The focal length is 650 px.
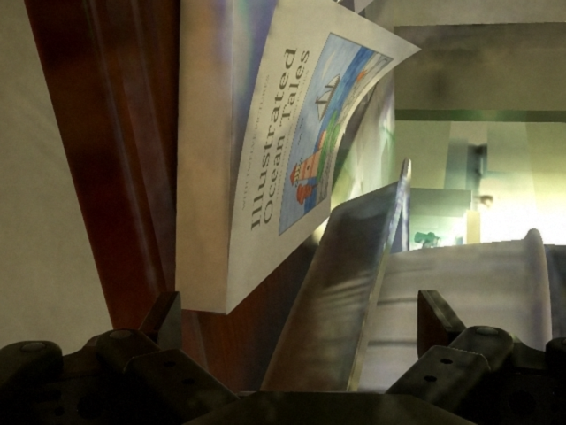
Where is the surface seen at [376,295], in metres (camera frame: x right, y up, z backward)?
(0.050, -0.044, -0.350)

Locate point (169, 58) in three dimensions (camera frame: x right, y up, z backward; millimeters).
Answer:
(-42, 57, -243)

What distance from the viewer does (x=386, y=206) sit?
463mm

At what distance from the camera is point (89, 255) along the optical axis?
1.268 ft

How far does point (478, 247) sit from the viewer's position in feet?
1.36

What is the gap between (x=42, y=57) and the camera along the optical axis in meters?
0.23

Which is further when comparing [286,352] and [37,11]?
[286,352]

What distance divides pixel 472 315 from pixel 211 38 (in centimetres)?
21.3

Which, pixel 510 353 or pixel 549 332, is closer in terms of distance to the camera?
pixel 510 353

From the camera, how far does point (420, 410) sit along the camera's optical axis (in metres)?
0.07

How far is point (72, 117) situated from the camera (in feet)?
0.80

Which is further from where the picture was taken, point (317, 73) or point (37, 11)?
point (317, 73)

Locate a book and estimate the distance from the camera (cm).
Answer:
(256, 135), 24.8 cm

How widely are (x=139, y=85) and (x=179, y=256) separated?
6.6 centimetres

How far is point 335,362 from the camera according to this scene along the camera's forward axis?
1.077 feet

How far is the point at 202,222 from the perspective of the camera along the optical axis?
24.8 cm

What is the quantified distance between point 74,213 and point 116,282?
0.362ft

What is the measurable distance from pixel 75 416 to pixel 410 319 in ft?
0.84
